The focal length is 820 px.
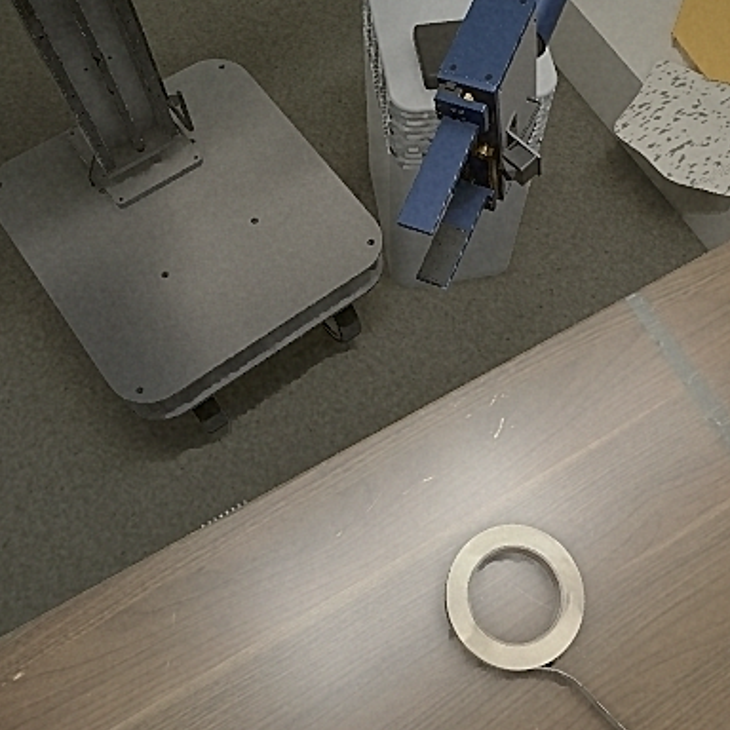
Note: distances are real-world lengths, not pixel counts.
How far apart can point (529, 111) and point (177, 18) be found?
1690 millimetres

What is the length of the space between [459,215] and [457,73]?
132mm

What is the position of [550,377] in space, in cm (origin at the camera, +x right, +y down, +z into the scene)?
(18.0, 1.2, 78.1)

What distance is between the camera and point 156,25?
2081mm

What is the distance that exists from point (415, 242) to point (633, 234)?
563 mm

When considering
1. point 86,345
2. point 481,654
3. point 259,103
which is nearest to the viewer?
point 481,654

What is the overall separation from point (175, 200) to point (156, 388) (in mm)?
350

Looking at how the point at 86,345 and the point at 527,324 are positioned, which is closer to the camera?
the point at 86,345

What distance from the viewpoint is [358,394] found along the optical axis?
5.585 ft

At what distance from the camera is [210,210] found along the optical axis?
4.768ft

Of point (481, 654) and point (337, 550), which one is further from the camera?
point (337, 550)

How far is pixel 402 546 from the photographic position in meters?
0.728

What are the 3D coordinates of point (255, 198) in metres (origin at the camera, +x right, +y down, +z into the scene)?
(-0.190, -0.295, 1.459)

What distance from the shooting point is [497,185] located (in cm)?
66.3

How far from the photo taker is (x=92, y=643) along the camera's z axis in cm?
71.1

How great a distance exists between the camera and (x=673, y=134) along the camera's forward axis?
5.337 ft

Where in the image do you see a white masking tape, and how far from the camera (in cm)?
(506, 658), 66.7 cm

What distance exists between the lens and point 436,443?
761 mm
